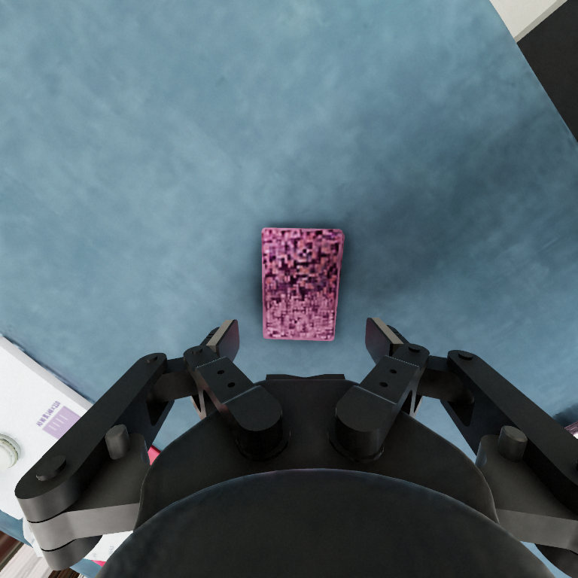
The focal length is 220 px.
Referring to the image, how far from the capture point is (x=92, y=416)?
6.9 cm

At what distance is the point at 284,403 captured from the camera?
0.241 feet

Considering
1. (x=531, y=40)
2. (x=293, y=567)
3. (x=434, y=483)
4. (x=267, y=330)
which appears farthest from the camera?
(x=531, y=40)

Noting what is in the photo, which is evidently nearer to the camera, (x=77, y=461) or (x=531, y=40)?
(x=77, y=461)

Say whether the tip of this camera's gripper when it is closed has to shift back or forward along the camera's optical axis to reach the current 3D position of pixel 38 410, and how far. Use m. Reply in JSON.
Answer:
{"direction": "forward", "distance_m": 0.069}

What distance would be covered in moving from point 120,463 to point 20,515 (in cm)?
41.5

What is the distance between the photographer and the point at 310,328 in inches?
7.21

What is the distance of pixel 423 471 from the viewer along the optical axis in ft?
0.171

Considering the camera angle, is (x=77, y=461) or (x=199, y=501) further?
(x=77, y=461)

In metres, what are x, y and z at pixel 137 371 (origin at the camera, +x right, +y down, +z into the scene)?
(-0.062, 0.034, 0.091)

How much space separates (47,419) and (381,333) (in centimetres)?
33.2

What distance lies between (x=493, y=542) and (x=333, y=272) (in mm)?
151

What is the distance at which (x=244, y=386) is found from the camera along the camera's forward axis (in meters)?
0.073

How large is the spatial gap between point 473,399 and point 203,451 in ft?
0.349

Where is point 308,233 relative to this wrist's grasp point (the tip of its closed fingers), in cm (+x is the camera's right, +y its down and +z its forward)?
(0.6, -6.7, 0.7)

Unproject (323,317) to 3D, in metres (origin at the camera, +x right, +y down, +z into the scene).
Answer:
(0.028, 0.023, 0.180)

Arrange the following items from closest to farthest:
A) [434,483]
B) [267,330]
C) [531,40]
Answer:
[434,483]
[267,330]
[531,40]

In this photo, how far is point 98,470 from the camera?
0.197ft

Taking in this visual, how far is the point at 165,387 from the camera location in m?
0.099

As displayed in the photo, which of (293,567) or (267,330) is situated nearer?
(293,567)

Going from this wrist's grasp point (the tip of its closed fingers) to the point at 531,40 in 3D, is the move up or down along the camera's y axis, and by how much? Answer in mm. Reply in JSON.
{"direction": "up", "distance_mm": 282}

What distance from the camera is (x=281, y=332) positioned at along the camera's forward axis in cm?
18.5

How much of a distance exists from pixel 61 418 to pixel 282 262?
0.277 m

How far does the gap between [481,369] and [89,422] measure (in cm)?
13.6

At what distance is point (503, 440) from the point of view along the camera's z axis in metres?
0.061

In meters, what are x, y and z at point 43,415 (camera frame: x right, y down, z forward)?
(-0.249, 0.128, 0.226)

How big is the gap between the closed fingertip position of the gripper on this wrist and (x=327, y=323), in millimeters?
35
